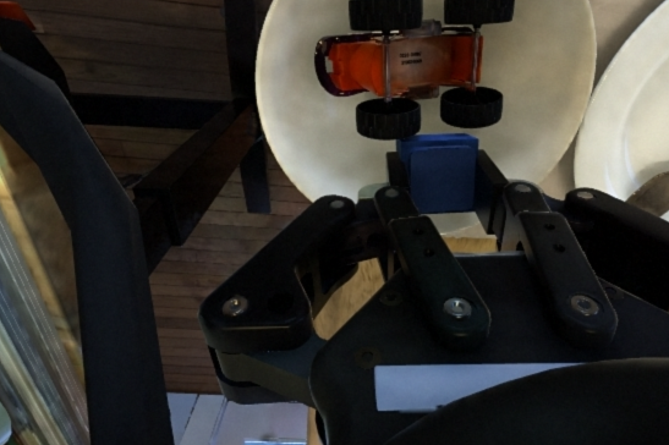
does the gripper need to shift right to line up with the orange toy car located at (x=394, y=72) no
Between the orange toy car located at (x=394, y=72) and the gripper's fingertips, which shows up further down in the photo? the gripper's fingertips
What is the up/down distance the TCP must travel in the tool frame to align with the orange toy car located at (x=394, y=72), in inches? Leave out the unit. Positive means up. +1.6
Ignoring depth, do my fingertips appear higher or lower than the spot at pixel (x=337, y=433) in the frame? higher
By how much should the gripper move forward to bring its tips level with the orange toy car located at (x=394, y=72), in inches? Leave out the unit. 0.7
